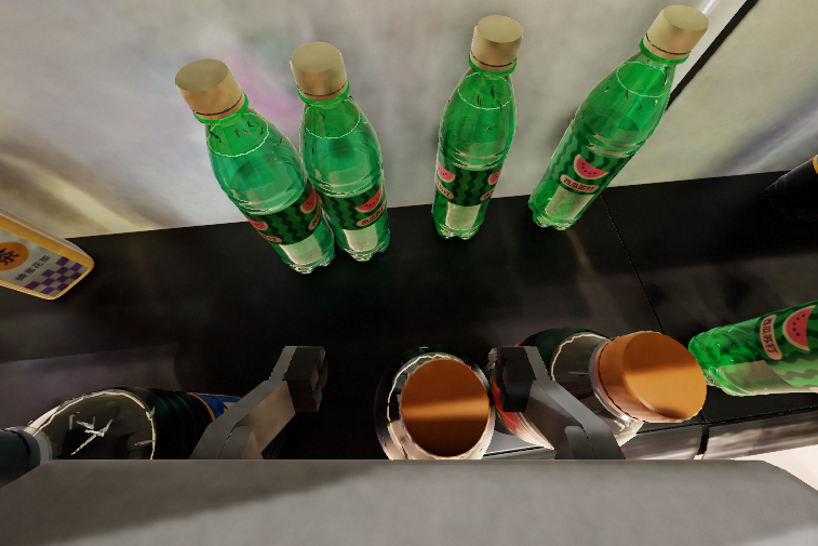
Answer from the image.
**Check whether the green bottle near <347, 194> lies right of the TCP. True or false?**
false

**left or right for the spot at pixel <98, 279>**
left

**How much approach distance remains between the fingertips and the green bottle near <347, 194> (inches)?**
5.9

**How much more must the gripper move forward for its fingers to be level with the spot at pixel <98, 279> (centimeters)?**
21.0

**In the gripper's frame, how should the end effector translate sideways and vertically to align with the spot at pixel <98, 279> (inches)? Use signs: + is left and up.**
[14.0, -4.4]

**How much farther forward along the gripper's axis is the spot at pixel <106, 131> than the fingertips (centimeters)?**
18.5

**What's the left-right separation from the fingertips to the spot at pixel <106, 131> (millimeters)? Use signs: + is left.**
252

